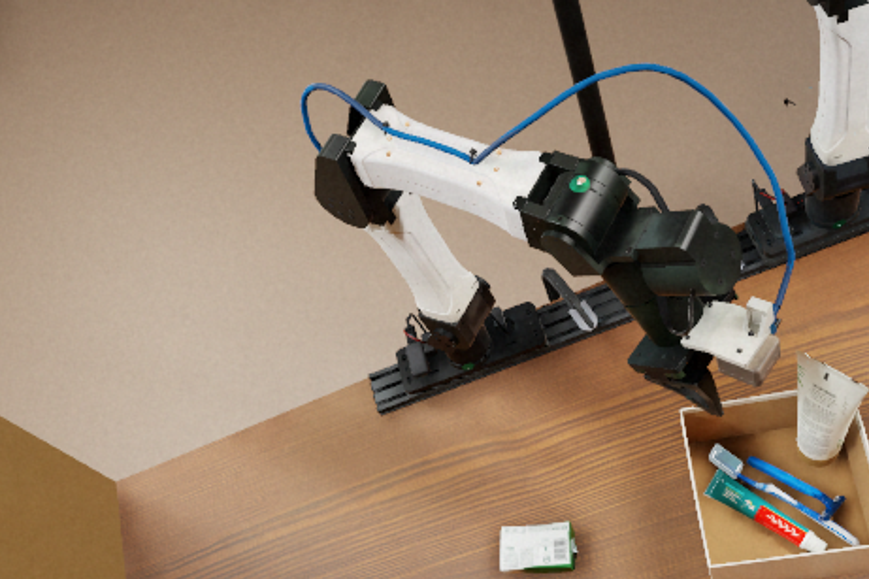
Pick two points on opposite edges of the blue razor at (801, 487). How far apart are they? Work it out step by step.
Real span: about 10.2 cm
Edge pixels: (758, 458), (836, 510)
Span in the image = sqrt((836 - 758)^2 + (510 - 458)^2) = 94 px
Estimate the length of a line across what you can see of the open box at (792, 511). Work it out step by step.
Real span: about 20.3 cm
Edge pixels: (773, 394), (804, 578)
Span in the image = sqrt((804 - 773)^2 + (578 - 394)^2) = 187 px
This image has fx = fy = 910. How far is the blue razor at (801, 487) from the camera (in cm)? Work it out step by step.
Depth = focal length * real span / span in the image = 910 * 10.2 / 94 = 98.7 cm
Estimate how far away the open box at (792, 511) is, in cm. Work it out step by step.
Depth = focal length * real span / span in the image = 910 * 20.3 / 187 = 98.8 cm
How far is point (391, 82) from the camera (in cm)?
260.0
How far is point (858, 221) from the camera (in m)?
1.145
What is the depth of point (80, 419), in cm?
236.3
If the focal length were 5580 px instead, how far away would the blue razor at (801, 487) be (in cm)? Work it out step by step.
Depth = focal length * real span / span in the image = 5580 * 10.2 / 94 = 605.5 cm
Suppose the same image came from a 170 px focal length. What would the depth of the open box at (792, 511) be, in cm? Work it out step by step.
Depth = focal length * real span / span in the image = 170 * 20.3 / 187 = 18.5 cm
